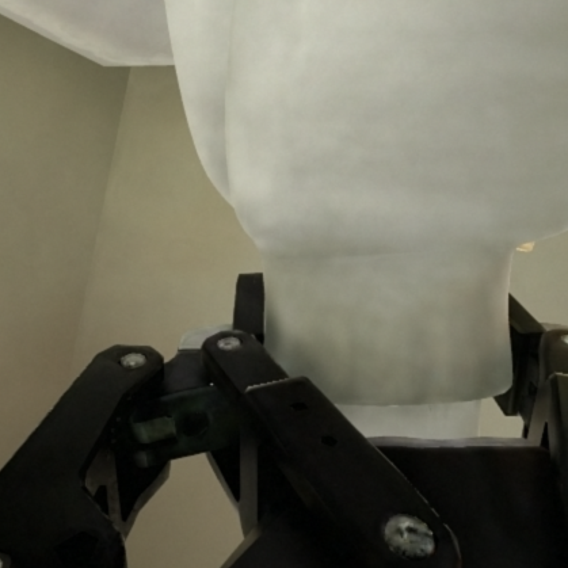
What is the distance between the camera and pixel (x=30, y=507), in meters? 0.079 m
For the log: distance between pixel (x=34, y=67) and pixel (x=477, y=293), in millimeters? 1122 mm
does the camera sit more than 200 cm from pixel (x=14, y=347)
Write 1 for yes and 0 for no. 0
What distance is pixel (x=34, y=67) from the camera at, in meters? 1.045 m
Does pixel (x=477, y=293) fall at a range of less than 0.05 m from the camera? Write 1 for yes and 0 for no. 0
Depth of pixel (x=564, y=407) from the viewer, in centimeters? 9.5 cm
